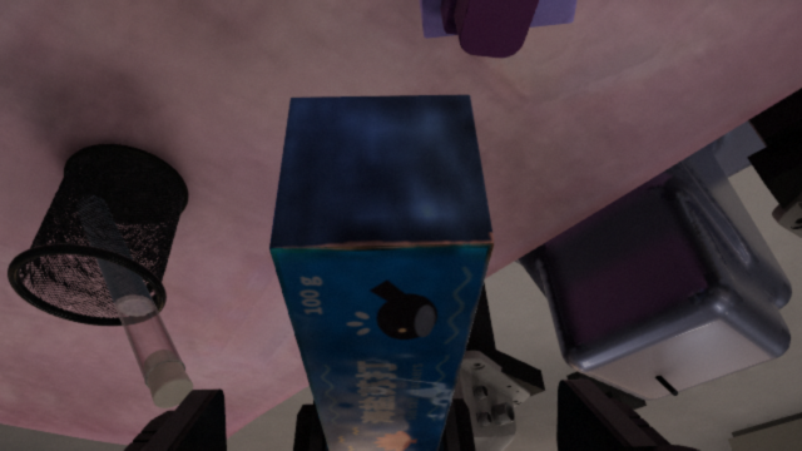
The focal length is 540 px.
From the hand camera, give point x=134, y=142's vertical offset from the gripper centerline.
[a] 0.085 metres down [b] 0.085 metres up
b
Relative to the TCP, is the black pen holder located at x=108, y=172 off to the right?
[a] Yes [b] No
b
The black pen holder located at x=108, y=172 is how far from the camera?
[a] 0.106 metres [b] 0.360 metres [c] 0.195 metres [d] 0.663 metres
b
